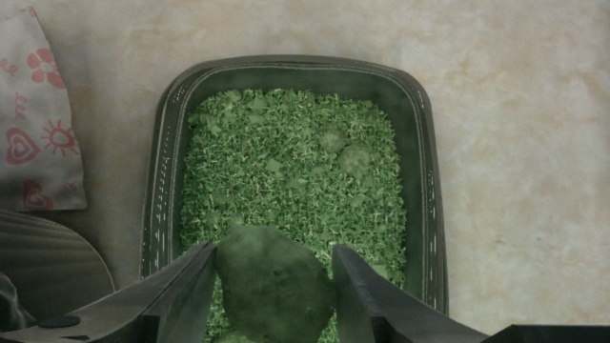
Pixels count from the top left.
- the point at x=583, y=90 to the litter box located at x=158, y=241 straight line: 50.4 centimetres
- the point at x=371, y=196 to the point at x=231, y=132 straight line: 16.0 centimetres
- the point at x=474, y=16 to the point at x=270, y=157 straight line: 30.2 centimetres
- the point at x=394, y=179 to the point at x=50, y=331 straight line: 37.9 centimetres
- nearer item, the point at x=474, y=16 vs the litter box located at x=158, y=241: the litter box located at x=158, y=241
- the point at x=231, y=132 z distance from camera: 41.4 centimetres
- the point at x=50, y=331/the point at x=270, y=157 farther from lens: the point at x=270, y=157
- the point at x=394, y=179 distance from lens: 41.9 centimetres
